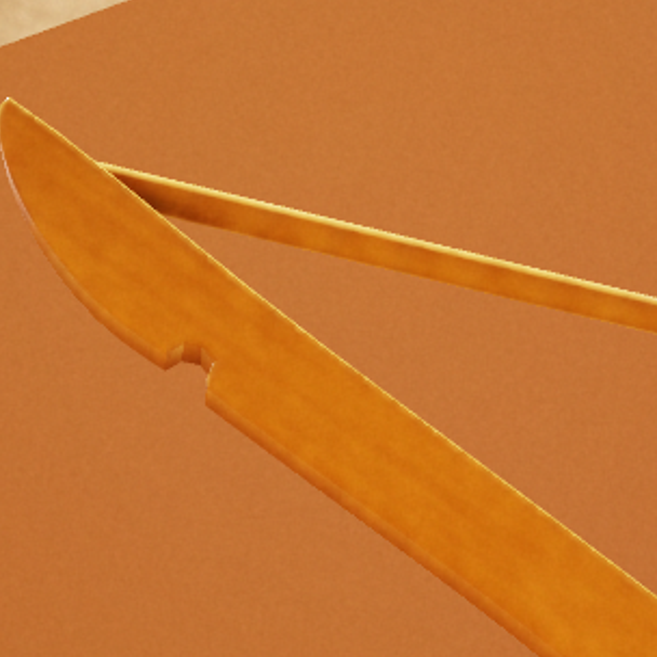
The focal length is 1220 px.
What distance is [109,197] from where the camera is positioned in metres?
0.267

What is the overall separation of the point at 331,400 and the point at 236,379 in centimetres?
2.0

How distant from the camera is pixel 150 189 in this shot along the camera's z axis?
27.4 centimetres

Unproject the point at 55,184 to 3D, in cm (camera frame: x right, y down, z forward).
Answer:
(-5.9, -3.1, 26.8)

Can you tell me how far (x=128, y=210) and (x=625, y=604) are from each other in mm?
132

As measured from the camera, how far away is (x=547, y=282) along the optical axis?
279 mm

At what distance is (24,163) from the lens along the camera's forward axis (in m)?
0.270

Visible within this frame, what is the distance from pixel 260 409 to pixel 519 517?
0.187ft

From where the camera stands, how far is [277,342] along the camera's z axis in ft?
0.839

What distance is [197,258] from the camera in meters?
0.262

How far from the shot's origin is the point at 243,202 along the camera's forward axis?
0.276 metres

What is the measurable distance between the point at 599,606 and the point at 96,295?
121 millimetres

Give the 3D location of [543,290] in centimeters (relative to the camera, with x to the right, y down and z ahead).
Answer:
(5.0, -0.9, 27.9)

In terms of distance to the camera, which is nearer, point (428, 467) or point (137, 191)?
point (428, 467)

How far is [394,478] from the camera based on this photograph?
245 millimetres

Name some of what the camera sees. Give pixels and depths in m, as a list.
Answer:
- brown wooden hanger [454, 511]: 0.243 m

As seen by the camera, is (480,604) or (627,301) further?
(627,301)

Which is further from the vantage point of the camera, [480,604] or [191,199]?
[191,199]
